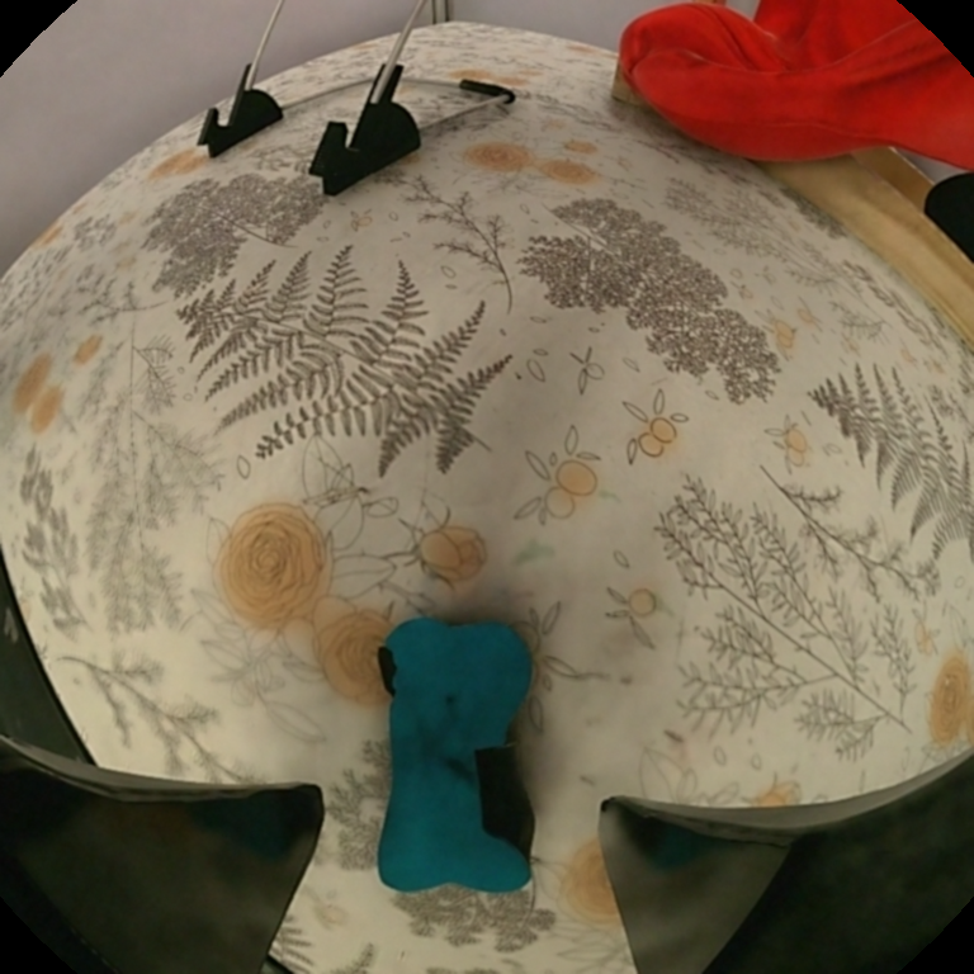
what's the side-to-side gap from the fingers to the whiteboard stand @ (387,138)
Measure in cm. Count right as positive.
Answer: -4.6
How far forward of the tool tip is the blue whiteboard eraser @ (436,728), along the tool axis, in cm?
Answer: 1.1
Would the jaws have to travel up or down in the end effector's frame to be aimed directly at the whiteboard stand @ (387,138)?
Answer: up
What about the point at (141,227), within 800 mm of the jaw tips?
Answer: Yep.
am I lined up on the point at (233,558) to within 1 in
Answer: Nope.
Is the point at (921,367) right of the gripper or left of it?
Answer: right
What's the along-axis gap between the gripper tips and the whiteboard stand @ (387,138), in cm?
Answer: 13.5
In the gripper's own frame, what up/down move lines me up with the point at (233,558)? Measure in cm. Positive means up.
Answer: 3.7
